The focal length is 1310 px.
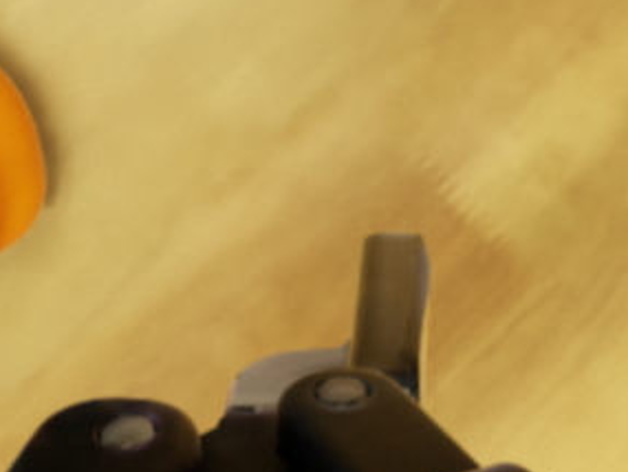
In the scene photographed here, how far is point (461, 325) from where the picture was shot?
307 millimetres

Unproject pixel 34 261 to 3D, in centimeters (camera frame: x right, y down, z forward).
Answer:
(-6.4, 0.6, 30.9)

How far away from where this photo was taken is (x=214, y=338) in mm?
313

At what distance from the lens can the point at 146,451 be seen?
111 millimetres

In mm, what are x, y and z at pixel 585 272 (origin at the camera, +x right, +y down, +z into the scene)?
(63, 8, 300)

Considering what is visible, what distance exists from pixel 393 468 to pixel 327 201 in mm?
194

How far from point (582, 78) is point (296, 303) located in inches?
3.31

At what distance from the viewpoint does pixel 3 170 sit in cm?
27.9

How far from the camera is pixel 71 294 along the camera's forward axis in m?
0.311

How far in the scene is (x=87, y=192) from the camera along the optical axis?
30.2cm

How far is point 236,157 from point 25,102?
0.151 feet

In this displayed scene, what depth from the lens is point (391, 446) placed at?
0.359ft

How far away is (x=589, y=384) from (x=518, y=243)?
0.041 meters

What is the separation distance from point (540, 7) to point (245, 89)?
67mm

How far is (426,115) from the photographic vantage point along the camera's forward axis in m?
0.289

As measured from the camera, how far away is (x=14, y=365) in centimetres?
31.9

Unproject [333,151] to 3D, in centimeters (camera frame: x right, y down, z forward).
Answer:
(0.5, -1.9, 29.4)

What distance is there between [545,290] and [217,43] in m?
0.093
